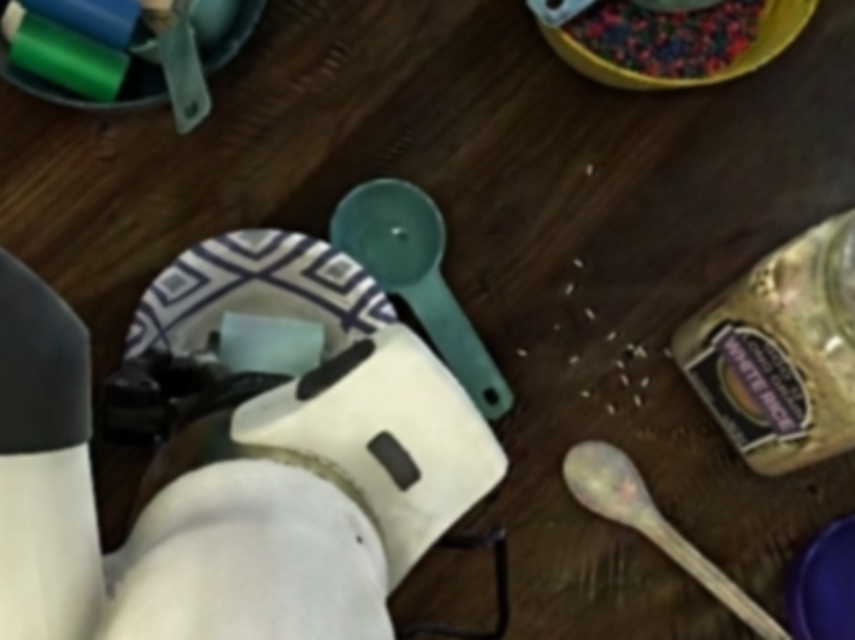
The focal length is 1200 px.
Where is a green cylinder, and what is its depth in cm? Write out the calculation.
Pixel: (46, 52)
Endpoints: (14, 35), (121, 82)
Size in the image = √((121 − 14)² + (82 − 35)²) = 117 px
True size ≈ 6.0 cm
Distance = focal length × true size ÷ size in the image = 1200 × 6.0 ÷ 117 = 61.5 cm
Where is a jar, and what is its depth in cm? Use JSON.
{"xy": [841, 366], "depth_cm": 54.2}
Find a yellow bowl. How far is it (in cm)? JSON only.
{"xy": [783, 15], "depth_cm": 66.4}
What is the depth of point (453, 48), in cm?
70.4
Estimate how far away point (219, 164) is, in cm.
68.5
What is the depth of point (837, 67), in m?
0.710
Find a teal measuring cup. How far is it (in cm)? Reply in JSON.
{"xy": [215, 11], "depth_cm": 63.5}
